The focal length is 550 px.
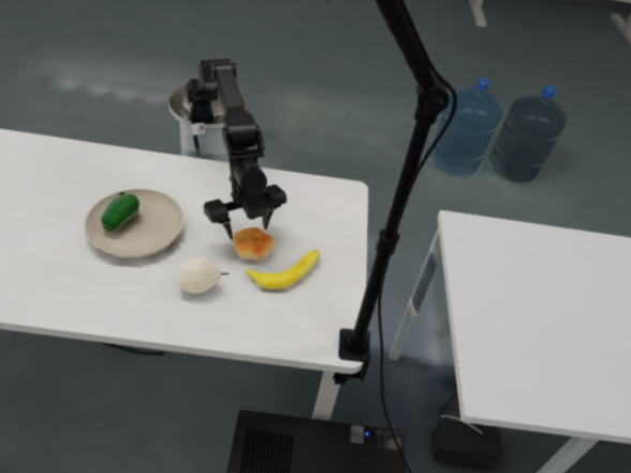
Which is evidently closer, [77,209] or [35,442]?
[77,209]

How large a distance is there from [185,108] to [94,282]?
70.2cm

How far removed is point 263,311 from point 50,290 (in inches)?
17.71

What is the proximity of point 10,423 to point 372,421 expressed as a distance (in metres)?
1.136

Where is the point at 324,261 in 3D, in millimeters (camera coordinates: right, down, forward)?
(21, 58, 1323)

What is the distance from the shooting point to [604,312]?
131.4 centimetres

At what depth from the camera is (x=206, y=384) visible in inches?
74.06

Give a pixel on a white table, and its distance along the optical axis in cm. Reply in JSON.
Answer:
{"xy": [596, 359], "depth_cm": 121.5}

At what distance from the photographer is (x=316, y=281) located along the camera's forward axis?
4.187ft

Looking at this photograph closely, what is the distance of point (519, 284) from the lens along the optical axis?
4.409 ft

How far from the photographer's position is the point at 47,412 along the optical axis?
1.756 meters

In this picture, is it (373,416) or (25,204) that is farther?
(373,416)

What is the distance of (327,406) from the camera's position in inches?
53.36

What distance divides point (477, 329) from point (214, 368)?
102.7 cm

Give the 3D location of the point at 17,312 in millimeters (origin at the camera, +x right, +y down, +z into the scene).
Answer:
(-604, 153, 1129)

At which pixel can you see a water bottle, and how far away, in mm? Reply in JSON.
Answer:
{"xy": [529, 152], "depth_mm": 2729}

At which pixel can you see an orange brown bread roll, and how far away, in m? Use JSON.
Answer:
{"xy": [248, 249], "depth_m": 1.272}

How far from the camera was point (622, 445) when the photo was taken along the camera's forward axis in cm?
190.3

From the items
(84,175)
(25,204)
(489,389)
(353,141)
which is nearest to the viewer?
(489,389)

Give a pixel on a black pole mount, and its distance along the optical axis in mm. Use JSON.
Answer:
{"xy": [353, 350], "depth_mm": 1141}

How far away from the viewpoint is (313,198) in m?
1.475
